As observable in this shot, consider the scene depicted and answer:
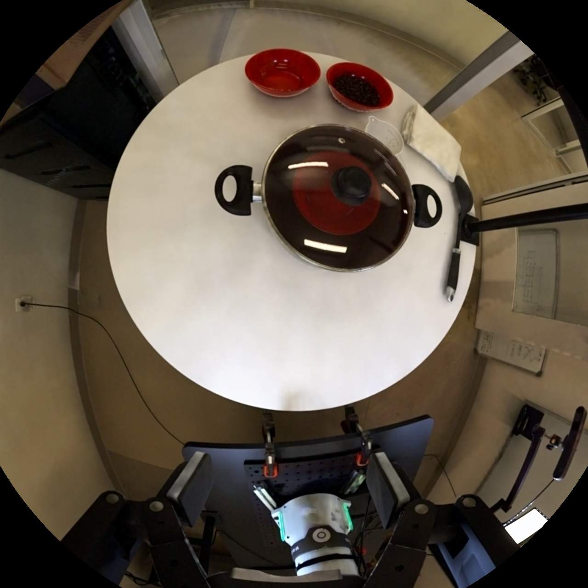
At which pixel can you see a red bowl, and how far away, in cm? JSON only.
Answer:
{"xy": [282, 62], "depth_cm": 36.4}

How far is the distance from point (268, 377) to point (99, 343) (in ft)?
4.259

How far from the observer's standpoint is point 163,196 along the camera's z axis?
0.393 m

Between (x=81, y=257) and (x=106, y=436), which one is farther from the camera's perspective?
(x=106, y=436)

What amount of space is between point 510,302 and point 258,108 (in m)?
1.650

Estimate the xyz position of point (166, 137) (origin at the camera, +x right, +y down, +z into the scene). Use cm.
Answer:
(-27.7, -34.0, 37.8)

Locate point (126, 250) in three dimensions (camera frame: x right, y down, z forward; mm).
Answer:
(-345, -89, 393)

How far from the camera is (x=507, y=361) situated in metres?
1.071

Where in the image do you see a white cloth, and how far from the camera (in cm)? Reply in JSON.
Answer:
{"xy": [420, 136], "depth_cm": 41.5}

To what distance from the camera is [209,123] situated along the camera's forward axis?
1.271 ft

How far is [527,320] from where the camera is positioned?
35.00 inches

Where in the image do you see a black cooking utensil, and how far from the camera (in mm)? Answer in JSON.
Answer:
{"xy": [466, 206], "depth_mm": 435}

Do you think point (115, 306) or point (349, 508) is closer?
point (349, 508)

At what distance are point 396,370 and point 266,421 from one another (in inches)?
12.39

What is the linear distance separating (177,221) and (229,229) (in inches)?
4.29

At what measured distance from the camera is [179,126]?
379mm

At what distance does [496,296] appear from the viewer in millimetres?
1164

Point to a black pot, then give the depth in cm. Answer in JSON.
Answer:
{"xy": [240, 207], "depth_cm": 31.4}

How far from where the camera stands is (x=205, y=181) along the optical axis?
15.78 inches

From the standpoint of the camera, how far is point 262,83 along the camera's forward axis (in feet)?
1.256

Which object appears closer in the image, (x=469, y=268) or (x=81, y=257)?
(x=469, y=268)
